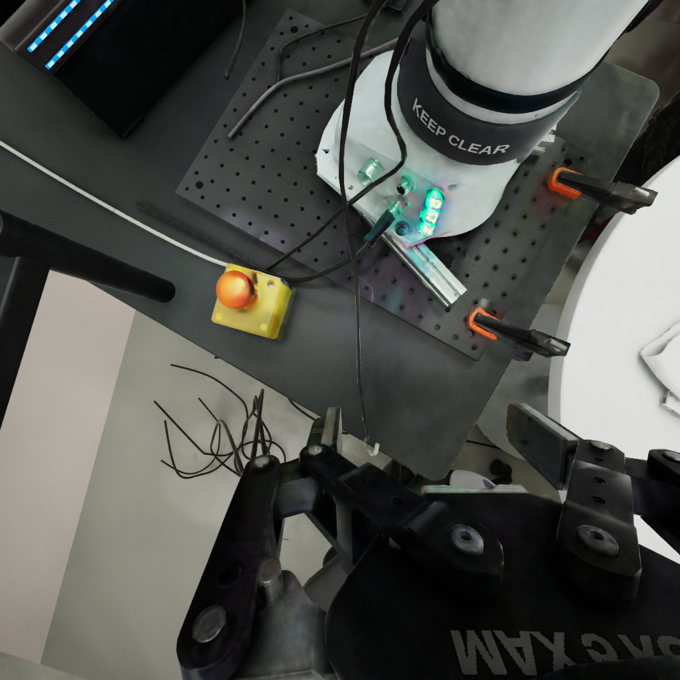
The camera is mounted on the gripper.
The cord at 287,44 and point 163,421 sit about 123.7 cm from each other.
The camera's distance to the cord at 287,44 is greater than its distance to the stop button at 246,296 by 8.9 cm.
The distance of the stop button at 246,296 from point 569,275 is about 129.7 cm.
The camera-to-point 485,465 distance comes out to 106.0 cm.
